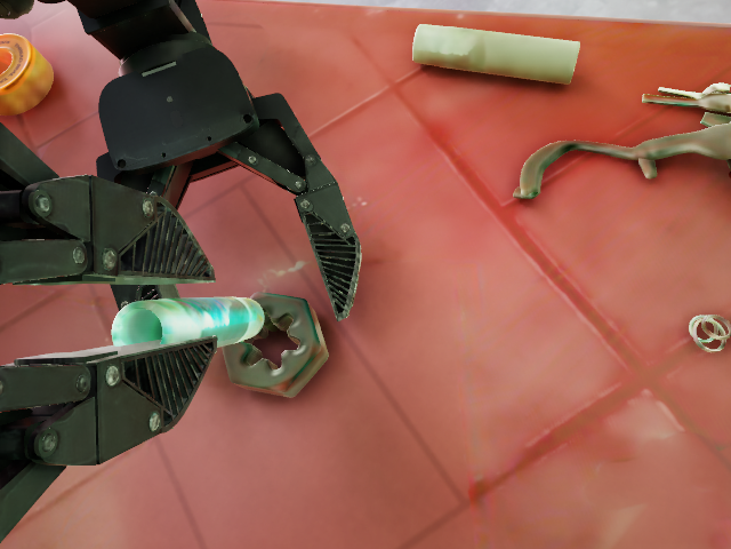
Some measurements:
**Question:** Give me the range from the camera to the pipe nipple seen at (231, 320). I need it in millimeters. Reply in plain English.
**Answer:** The distance between the lens and the pipe nipple seen at (231, 320) is 213 millimeters.

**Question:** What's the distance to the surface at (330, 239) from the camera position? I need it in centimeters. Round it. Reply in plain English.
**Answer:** From the lens, the surface at (330, 239) is about 28 centimeters away.

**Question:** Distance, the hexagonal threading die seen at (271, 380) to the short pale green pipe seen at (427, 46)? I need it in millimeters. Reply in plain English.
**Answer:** Taking depth into account, the hexagonal threading die seen at (271, 380) and the short pale green pipe seen at (427, 46) are 238 millimeters apart.

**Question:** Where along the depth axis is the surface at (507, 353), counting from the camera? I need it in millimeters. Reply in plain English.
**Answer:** The camera is separated from the surface at (507, 353) by 294 millimeters.

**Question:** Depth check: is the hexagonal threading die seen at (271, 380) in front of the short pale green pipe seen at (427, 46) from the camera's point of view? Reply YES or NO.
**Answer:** YES

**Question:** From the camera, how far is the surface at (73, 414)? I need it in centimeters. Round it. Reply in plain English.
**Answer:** The depth of the surface at (73, 414) is 12 centimeters.

